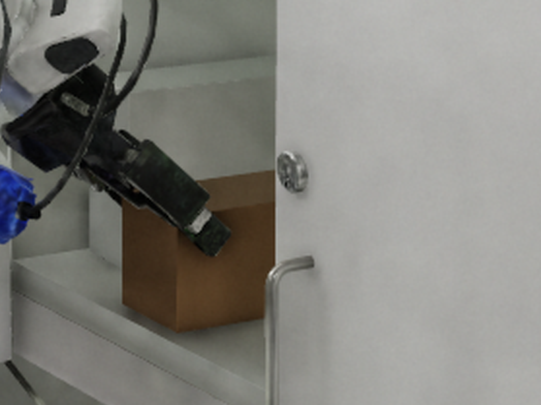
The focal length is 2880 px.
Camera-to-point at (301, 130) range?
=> 1.67 m
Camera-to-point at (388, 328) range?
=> 1.62 m
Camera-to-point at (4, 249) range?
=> 2.04 m
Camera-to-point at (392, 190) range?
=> 1.60 m
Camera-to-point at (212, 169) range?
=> 2.05 m
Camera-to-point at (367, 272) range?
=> 1.63 m
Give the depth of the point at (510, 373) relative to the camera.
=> 1.52 m
